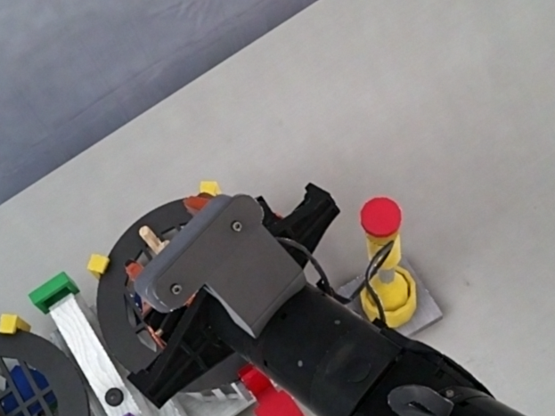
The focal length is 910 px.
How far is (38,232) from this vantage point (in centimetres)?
82.4

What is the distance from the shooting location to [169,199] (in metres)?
0.819

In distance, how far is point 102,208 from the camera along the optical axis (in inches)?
32.49

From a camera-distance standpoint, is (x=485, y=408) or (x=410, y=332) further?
(x=410, y=332)

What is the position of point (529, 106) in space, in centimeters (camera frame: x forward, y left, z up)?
(80.7, -22.4, 9.0)

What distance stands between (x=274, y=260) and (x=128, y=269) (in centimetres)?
14.0

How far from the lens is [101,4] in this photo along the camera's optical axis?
820 mm

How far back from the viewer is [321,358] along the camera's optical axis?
18.35 inches

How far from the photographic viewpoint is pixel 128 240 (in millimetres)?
686

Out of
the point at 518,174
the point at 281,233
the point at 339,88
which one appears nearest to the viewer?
the point at 281,233

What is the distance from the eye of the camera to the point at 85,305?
0.717 meters

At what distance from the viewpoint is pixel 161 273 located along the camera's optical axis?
45.9 centimetres

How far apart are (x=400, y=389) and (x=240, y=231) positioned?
0.128 meters

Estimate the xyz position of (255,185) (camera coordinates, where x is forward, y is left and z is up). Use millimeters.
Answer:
(813, 20, 20)

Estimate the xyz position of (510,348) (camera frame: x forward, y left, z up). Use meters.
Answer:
(0.723, -0.184, -0.111)

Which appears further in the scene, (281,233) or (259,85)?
(259,85)

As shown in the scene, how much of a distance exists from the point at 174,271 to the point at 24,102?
0.463 meters

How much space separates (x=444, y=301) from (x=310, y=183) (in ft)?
0.748

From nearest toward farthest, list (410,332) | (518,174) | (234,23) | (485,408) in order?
(485,408)
(410,332)
(518,174)
(234,23)

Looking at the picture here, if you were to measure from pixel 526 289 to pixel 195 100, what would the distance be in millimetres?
347

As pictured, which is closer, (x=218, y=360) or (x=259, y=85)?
(x=218, y=360)

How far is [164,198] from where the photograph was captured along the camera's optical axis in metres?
0.821

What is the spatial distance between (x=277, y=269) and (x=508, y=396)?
1.007 ft
